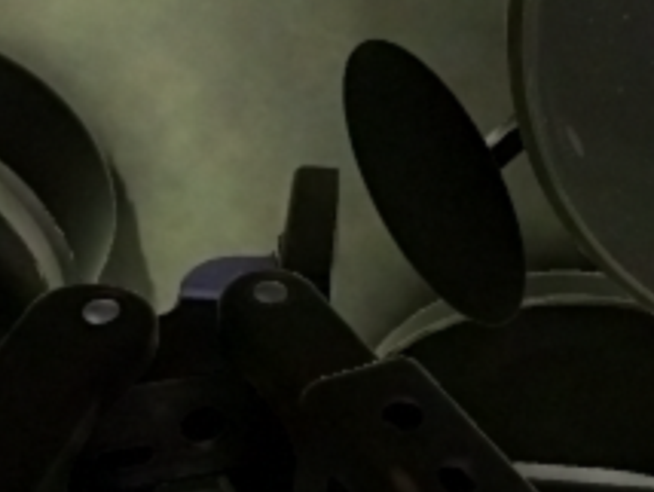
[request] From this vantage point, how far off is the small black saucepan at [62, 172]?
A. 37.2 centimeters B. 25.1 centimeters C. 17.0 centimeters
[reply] A
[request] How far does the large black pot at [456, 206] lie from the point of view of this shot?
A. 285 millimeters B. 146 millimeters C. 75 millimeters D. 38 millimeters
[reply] A
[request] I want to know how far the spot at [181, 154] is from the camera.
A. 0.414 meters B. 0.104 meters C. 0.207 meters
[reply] A
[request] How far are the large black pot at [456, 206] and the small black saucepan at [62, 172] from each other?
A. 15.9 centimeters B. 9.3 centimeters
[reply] A
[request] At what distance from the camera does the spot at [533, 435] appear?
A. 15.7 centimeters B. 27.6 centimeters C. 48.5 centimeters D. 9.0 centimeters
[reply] C
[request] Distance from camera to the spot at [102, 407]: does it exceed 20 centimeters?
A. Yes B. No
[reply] B
